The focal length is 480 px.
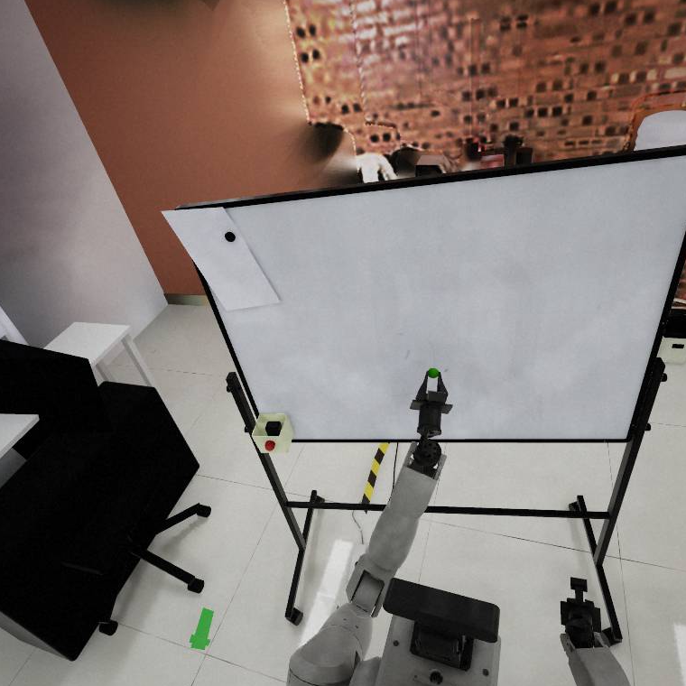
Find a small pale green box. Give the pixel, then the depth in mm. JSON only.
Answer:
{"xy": [260, 432], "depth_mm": 1635}

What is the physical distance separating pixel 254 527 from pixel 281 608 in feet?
1.449

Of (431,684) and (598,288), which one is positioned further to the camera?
(598,288)

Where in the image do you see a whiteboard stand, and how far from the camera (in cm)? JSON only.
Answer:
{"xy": [575, 341], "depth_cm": 127.9}

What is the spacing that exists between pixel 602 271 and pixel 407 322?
0.490m

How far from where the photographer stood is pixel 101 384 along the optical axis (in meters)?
2.485

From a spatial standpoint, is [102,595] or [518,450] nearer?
[102,595]

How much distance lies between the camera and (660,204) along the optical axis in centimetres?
102.8

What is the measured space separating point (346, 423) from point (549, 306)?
0.747m

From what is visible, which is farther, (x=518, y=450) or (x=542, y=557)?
(x=518, y=450)

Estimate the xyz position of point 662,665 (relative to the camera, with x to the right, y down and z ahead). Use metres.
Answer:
(1.146, 1.156, 1.710)

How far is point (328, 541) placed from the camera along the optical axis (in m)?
2.302

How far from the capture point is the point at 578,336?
4.157 feet

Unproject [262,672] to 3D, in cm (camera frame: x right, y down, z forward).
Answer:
(-32.3, 132.1, 191.0)

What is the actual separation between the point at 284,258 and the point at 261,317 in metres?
0.215

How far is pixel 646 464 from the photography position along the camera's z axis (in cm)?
232.9

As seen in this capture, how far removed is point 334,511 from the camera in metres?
2.422

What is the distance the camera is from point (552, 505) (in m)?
2.246

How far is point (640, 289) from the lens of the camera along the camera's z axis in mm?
1158

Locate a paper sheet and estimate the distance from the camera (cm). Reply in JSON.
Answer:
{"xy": [203, 241], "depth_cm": 123.8}
